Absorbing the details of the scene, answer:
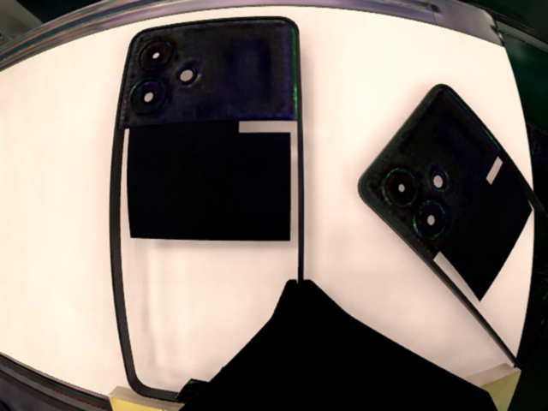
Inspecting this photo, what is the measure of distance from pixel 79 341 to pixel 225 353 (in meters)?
0.09

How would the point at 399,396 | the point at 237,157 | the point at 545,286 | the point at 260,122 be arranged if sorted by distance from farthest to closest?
the point at 545,286 > the point at 260,122 > the point at 237,157 > the point at 399,396

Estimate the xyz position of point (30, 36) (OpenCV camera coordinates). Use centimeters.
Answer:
(-18.7, -13.0, 12.6)

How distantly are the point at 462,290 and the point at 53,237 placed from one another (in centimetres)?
21.9

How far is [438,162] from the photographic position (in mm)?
111

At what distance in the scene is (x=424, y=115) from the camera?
0.11 m

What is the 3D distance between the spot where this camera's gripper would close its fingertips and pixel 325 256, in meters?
0.02

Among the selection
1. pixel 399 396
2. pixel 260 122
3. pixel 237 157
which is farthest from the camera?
pixel 260 122

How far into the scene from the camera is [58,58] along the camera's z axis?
0.12 meters

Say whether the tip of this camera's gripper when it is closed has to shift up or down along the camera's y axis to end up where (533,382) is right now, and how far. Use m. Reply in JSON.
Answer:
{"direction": "down", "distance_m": 0.212}

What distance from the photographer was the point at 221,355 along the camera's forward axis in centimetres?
11.6

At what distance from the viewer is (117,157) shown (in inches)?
3.98

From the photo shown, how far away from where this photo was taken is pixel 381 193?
0.362ft

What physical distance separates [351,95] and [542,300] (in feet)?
1.14

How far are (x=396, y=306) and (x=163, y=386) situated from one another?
0.12 m

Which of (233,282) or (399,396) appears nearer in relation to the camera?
(399,396)

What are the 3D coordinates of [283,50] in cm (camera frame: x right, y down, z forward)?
(0.4, -6.3, 10.1)

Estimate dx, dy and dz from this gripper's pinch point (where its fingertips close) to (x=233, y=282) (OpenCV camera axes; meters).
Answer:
(-0.027, 0.001, 0.017)

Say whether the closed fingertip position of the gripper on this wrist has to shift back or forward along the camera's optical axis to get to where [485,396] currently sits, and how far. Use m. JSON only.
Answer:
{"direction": "back", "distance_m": 0.075}

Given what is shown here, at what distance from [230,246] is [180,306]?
0.124 feet

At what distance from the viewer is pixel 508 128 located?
0.12m

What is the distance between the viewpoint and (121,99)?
0.10 m

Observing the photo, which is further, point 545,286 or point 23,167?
point 545,286

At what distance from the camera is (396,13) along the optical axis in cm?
12.2

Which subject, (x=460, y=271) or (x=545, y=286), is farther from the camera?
(x=545, y=286)

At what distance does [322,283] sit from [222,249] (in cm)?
4.6

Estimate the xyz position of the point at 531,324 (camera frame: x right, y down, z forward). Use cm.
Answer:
(31.0, 14.3, 21.2)
